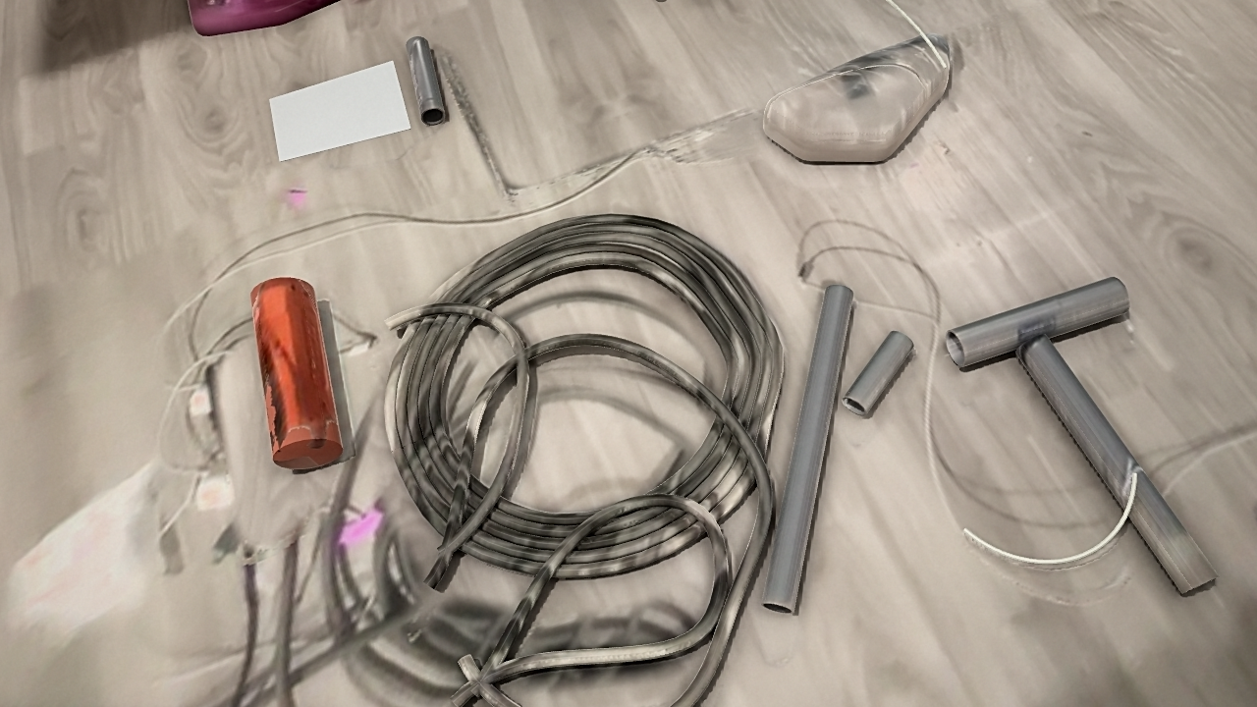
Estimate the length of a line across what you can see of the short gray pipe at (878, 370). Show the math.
Physical size: about 7.9 cm
Endpoints: (851, 411), (904, 335)
Apparent size = sqrt((904 - 851)^2 + (411 - 335)^2) = 93 px
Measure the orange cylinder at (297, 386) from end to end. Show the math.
Physical size: about 17.6 cm
Endpoints: (283, 277), (309, 468)
Apparent size = sqrt((309 - 283)^2 + (468 - 277)^2) = 193 px
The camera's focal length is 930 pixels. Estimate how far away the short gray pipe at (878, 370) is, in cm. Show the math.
Distance = focal length * physical size / apparent size = 930 * 7.9 / 93 = 79.0 cm
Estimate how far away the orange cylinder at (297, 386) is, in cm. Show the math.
Distance = focal length * physical size / apparent size = 930 * 17.6 / 193 = 84.8 cm
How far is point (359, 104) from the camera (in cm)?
99.6
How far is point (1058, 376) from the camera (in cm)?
74.4
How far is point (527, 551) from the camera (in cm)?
74.1
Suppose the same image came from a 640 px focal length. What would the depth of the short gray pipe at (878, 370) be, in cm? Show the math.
Distance = focal length * physical size / apparent size = 640 * 7.9 / 93 = 54.4 cm
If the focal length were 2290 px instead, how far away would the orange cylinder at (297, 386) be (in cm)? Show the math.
Distance = focal length * physical size / apparent size = 2290 * 17.6 / 193 = 208.8 cm
